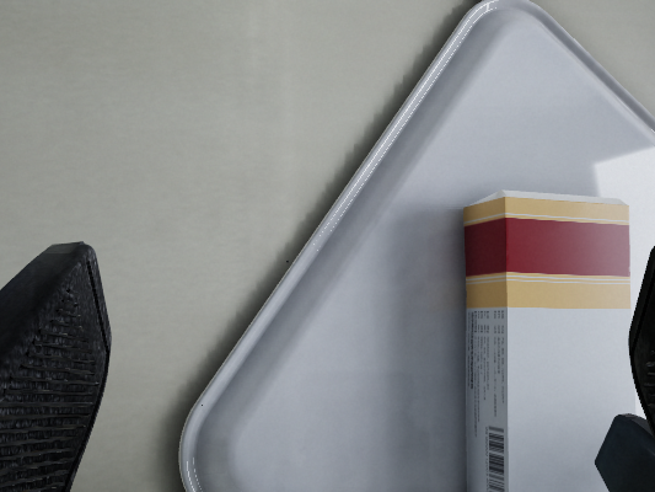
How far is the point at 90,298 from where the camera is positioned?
129 mm

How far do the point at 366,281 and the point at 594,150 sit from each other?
0.419ft

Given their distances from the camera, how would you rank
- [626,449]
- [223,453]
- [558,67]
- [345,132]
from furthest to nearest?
[558,67]
[345,132]
[223,453]
[626,449]

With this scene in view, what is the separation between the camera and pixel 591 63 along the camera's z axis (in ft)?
1.280

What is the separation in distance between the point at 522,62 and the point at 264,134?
12.0 centimetres

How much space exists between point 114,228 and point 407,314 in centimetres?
11.6

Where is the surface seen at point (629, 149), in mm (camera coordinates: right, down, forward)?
(138, -44, 383)

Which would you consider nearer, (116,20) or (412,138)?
(116,20)

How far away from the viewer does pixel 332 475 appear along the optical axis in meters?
0.314

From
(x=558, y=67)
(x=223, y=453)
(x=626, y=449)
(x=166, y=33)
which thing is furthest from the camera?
(x=558, y=67)

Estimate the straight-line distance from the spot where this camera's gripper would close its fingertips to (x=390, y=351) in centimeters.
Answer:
19.9

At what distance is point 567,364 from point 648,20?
0.194 m

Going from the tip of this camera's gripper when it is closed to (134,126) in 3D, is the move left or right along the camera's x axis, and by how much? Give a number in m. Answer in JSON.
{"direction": "left", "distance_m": 0.078}

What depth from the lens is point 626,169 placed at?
381mm

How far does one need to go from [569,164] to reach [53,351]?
0.970ft

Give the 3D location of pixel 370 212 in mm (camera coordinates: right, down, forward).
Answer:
(17, -13, 334)

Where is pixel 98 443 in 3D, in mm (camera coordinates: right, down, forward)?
(-80, 69, 298)

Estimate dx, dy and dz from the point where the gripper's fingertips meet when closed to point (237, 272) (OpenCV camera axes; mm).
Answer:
(-41, 2, 191)

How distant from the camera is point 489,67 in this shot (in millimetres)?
359

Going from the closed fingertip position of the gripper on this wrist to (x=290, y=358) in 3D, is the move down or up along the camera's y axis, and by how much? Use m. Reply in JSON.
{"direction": "down", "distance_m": 0.034}

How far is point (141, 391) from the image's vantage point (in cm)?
30.6

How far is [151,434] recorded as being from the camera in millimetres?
305

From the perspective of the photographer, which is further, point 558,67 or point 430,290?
point 558,67

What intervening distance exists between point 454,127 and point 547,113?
48 millimetres

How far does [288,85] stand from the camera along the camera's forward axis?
0.339 metres

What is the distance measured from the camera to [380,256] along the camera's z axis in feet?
1.085

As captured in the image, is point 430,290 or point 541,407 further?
point 430,290
